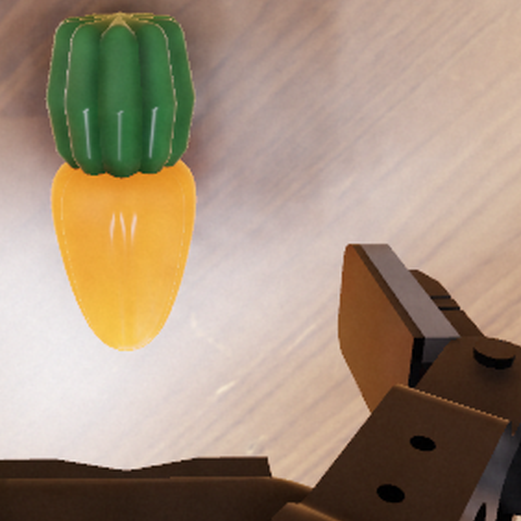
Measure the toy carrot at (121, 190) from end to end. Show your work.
Real size ~ 9.1 cm
Endpoints: (121, 12), (121, 351)
Apparent size = 351 - 12 = 339 px
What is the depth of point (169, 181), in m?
0.20
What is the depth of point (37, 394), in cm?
25.8
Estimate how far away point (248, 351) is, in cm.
25.4
